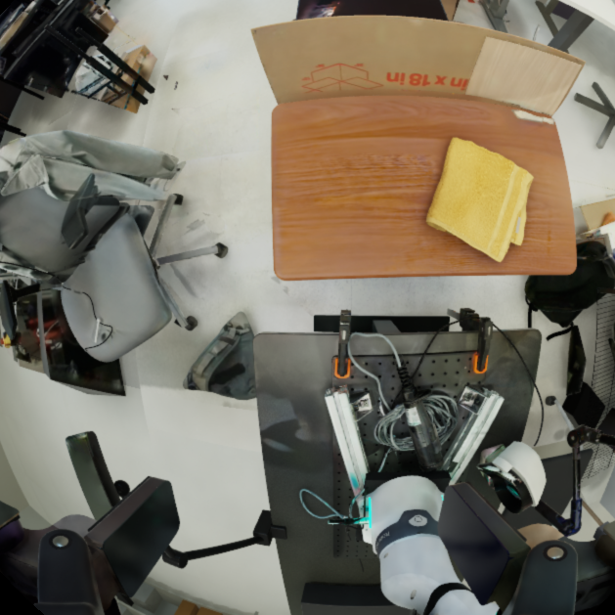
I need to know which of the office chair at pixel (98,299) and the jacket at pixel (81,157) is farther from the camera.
office chair
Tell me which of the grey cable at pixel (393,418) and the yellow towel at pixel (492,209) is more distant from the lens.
grey cable
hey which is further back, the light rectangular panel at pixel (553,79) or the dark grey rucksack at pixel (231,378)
dark grey rucksack
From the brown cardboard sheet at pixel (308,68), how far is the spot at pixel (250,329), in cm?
101
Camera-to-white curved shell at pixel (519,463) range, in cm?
36
